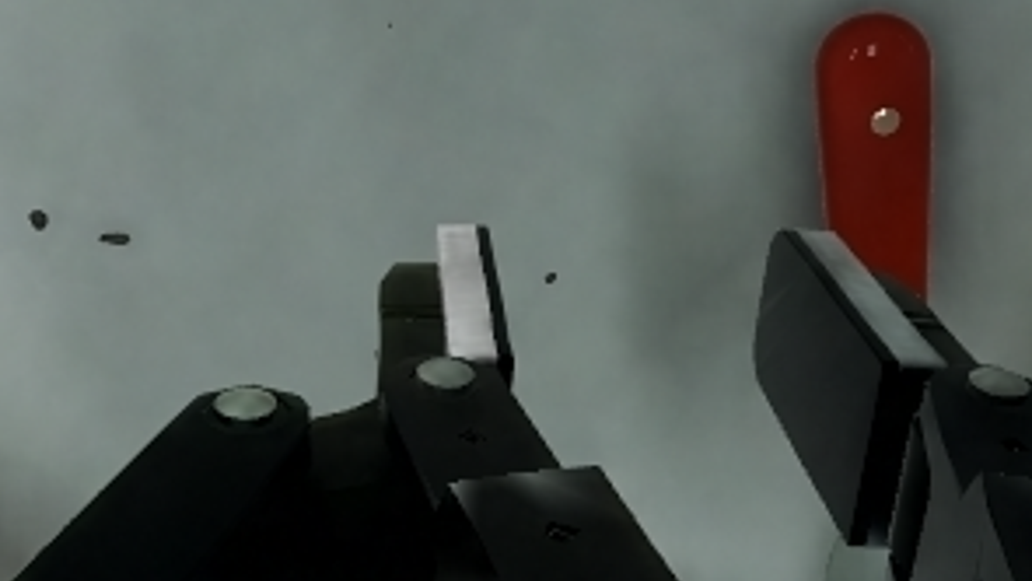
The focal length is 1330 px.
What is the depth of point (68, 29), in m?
0.224
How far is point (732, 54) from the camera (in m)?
0.224
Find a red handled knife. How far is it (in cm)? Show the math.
Pixel: (883, 117)
Edge pixels: (819, 157), (930, 157)
Size in the image = 930 - 819 = 111 px
True size ≈ 1.7 cm
Depth = focal length · true size / size in the image = 1330 · 1.7 / 111 = 20.4 cm
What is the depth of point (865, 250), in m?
0.226
